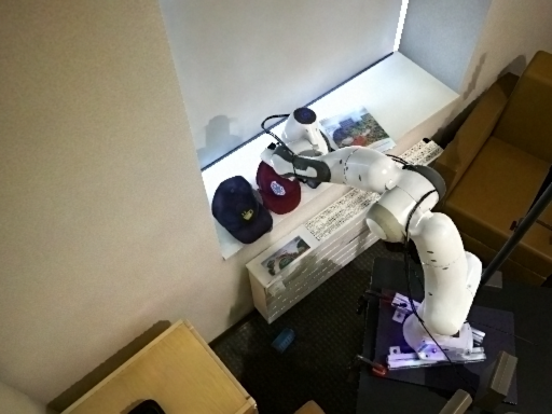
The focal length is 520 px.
Q: distance from camera to the dark blue cap at [250, 219]?
A: Around 1.91 m
Q: Guess how far the spot at [363, 248] is from the lens.
A: Around 2.56 m
Q: Please compute the straight-line distance between the spot at [225, 313] and the spot at [537, 168].
A: Around 1.65 m
Q: Where along the depth axis is the printed magazine at [353, 126], counting from the camera?
A: Around 2.24 m
Q: In the actual world, the printed magazine at [353, 126] is how far from the dark blue cap at [250, 219]?
A: Around 0.67 m
Q: Checking: how far is the spot at [312, 317] from my camera right now?
A: Around 2.59 m
